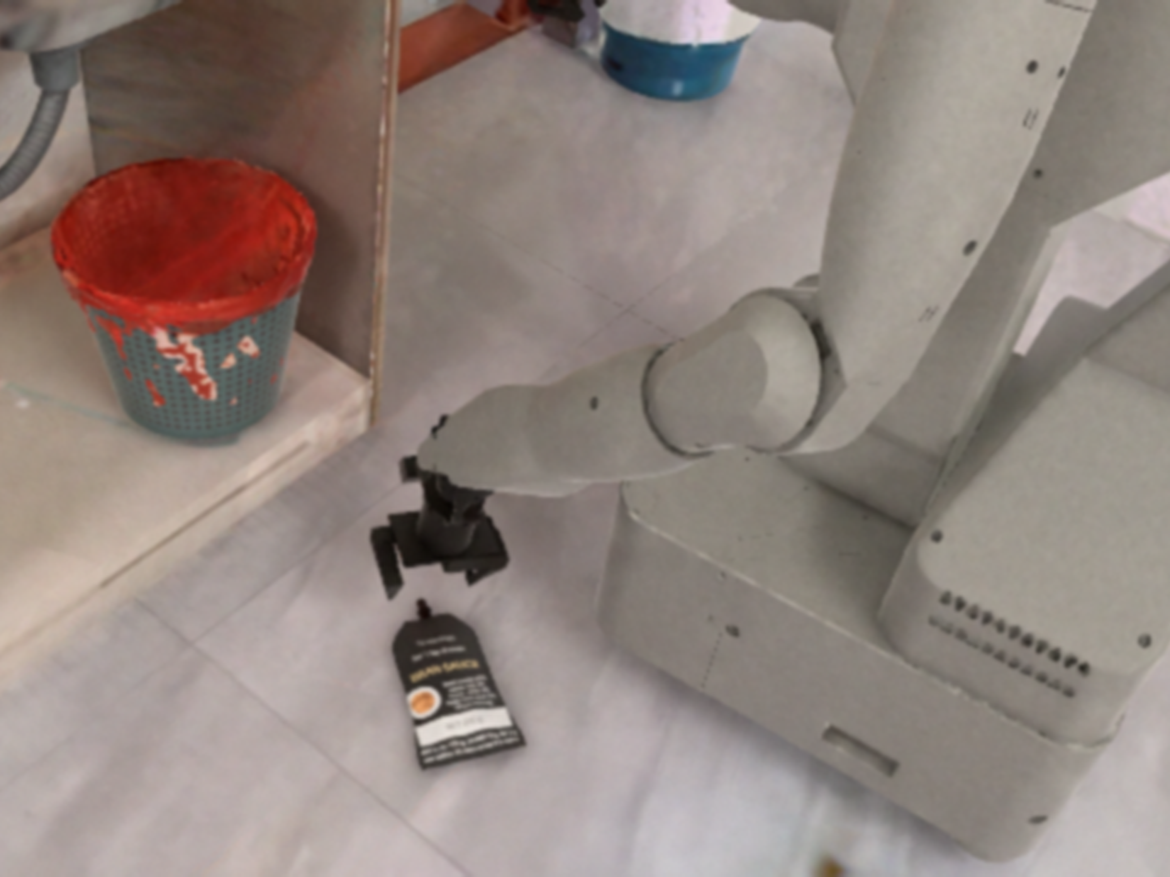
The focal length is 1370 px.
### how wide the black spouted packet is? Report lengths in m.
Approximately 0.09 m

### Work out how far the red-lined wastebin is from the camera's viewpoint. Report lengths in m.
Approximately 1.62 m

### Estimate the red-lined wastebin's real width, not how big it looks in the image. Report lengths in m.
Approximately 0.26 m

### Please compute the straight-line distance between the black spouted packet at (x=435, y=651) and the red-lined wastebin at (x=179, y=242). Report lengths in m.
Approximately 0.57 m

